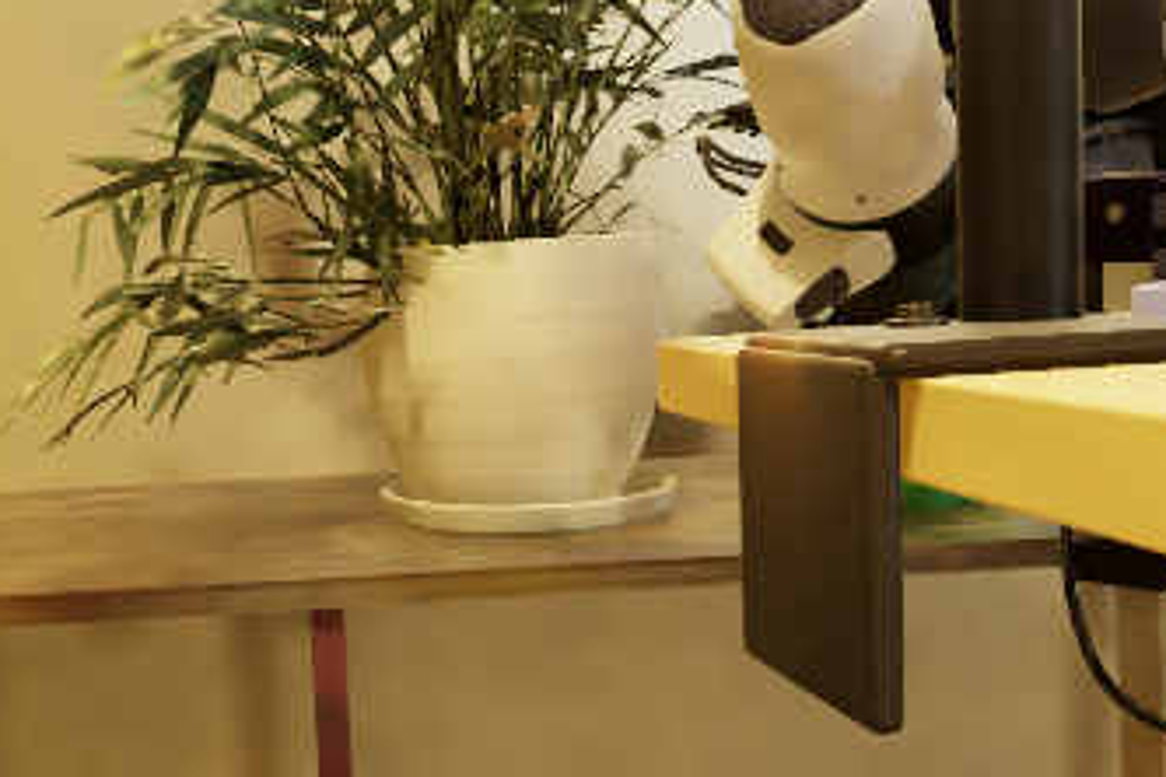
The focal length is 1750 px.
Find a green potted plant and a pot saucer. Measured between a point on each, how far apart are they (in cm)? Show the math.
Green potted plant: at (477, 379), depth ≈ 94.1 cm
Pot saucer: at (639, 488), depth ≈ 106.7 cm
Gap in the image plane ≈ 11.7 cm
Depth gap = 106.7 - 94.1 = 12.6 cm
Total distance = √(gap in the image plane² + depth gap²) = √(11.7² + 12.6²) = 17.2 cm
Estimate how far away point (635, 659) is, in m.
1.292
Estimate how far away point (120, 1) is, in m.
1.200
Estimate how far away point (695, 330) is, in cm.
126.7
